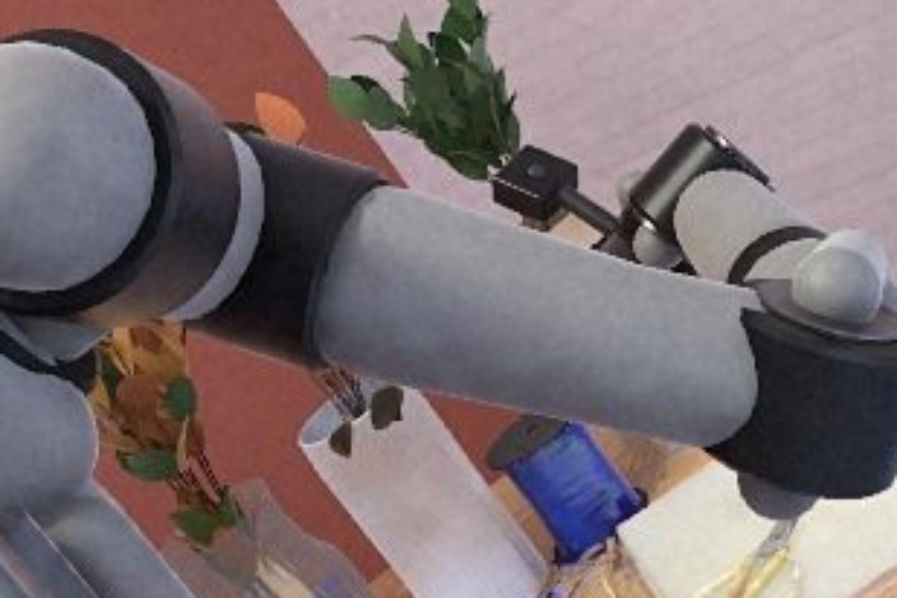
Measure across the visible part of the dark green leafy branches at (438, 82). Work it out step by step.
Real span ≈ 12.0 cm
Opposite edges: (412, 136), (478, 3)
Apparent span = sqrt((478 - 412)^2 + (136 - 3)^2) = 148 px
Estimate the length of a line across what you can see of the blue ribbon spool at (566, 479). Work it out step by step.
Real span ≈ 7.0 cm
Opposite edges: (534, 511), (600, 447)
Apparent span = sqrt((600 - 534)^2 + (511 - 447)^2) = 92 px
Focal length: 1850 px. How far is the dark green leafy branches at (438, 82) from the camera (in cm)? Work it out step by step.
Distance from the camera = focal length * real span / apparent span = 1850 * 12.0 / 148 = 150.0 cm
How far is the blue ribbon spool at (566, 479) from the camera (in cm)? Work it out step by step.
Distance from the camera = focal length * real span / apparent span = 1850 * 7.0 / 92 = 140.8 cm
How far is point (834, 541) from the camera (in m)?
1.210
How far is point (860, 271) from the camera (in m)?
0.727
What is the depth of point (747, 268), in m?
0.858
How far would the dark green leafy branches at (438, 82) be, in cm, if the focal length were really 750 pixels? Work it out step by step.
Distance from the camera = focal length * real span / apparent span = 750 * 12.0 / 148 = 60.8 cm
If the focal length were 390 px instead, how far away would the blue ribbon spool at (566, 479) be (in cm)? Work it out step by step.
Distance from the camera = focal length * real span / apparent span = 390 * 7.0 / 92 = 29.7 cm
